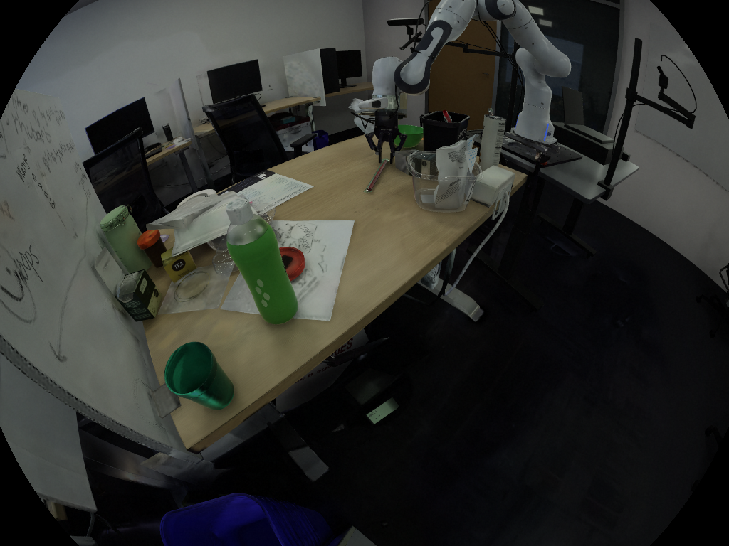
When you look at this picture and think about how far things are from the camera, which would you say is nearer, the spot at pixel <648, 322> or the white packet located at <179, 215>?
That's the white packet located at <179, 215>.
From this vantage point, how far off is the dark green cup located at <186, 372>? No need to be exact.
31 centimetres, roughly.
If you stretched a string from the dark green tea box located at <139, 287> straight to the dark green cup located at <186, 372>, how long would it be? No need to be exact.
It's about 24 centimetres.
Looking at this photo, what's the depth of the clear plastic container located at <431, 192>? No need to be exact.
I'd say 59 centimetres.
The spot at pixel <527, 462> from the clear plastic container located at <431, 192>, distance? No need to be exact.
Roughly 107 centimetres.
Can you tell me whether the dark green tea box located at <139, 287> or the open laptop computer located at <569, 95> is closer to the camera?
Pretty sure it's the dark green tea box.
